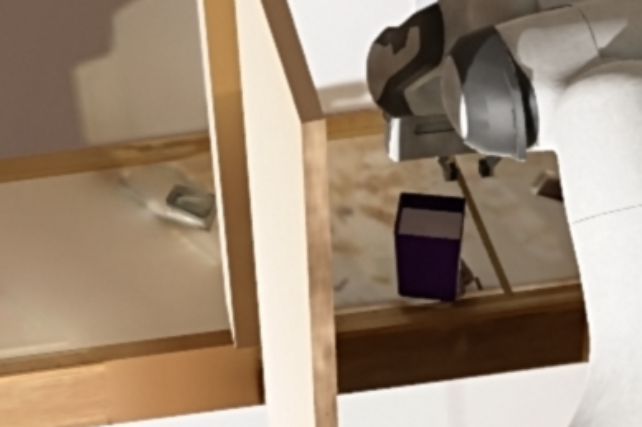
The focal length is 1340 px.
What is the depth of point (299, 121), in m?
0.894
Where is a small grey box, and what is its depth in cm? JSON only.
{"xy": [184, 208], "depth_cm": 167.7}
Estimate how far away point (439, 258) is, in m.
1.485
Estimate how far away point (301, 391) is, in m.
1.098
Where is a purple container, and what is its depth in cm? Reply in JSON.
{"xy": [426, 223], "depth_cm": 152.3}
